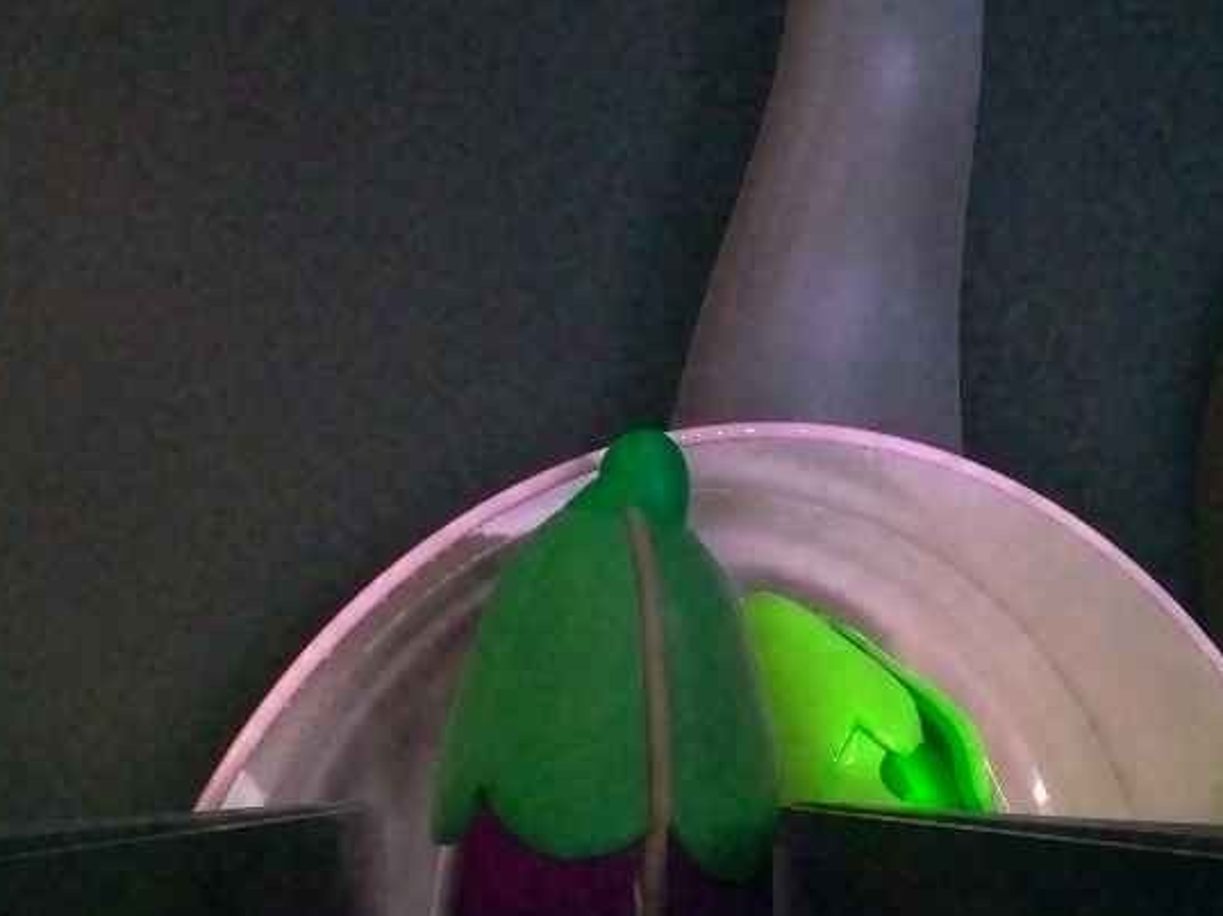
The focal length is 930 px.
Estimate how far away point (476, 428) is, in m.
0.111
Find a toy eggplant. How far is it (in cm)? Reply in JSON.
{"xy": [617, 773], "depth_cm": 6.5}
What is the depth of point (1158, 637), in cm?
9.8
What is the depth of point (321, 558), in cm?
10.5
